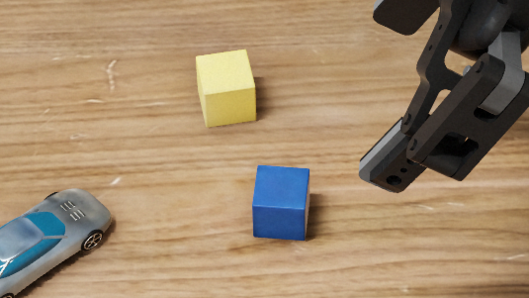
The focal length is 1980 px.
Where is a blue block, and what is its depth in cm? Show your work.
Pixel: (287, 191)
Edge pixels: (278, 238), (283, 166)
Apparent size = sqrt((283 - 278)^2 + (238 - 166)^2) = 72 px
Physical size ≈ 3.5 cm
Depth = focal length * physical size / apparent size = 1980 * 3.5 / 72 = 96.2 cm
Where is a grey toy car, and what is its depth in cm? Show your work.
Pixel: (72, 210)
Edge pixels: (5, 224), (40, 276)
Apparent size = sqrt((40 - 5)^2 + (276 - 224)^2) = 63 px
Physical size ≈ 2.9 cm
Depth = focal length * physical size / apparent size = 1980 * 2.9 / 63 = 91.1 cm
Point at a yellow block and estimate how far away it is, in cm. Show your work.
Pixel: (228, 88)
Edge pixels: (221, 52), (231, 123)
Apparent size = sqrt((231 - 221)^2 + (123 - 52)^2) = 72 px
Physical size ≈ 3.6 cm
Depth = focal length * physical size / apparent size = 1980 * 3.6 / 72 = 99.0 cm
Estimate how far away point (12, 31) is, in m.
1.033
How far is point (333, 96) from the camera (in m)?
1.009
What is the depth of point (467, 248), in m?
0.955
